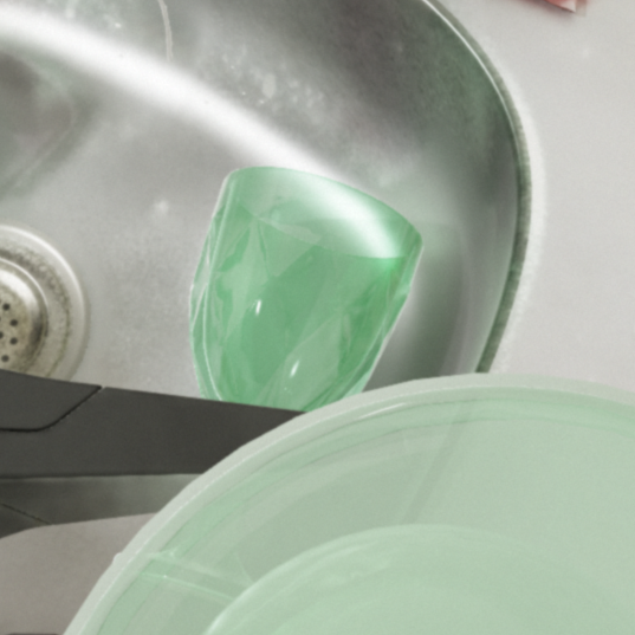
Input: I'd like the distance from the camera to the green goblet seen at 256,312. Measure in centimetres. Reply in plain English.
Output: Along the camera's viewing axis, the green goblet seen at 256,312 is 50.0 centimetres out.
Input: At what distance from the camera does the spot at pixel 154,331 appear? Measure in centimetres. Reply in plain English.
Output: From the look of it, the spot at pixel 154,331 is 57.8 centimetres from the camera.
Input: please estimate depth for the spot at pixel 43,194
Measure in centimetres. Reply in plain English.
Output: The spot at pixel 43,194 lies at roughly 60.0 centimetres from the camera.
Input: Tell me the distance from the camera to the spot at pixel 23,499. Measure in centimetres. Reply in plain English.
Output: From the look of it, the spot at pixel 23,499 is 17.5 centimetres from the camera.
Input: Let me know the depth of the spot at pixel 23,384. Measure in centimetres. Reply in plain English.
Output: From the look of it, the spot at pixel 23,384 is 16.6 centimetres from the camera.
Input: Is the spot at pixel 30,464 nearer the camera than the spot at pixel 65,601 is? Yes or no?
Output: yes
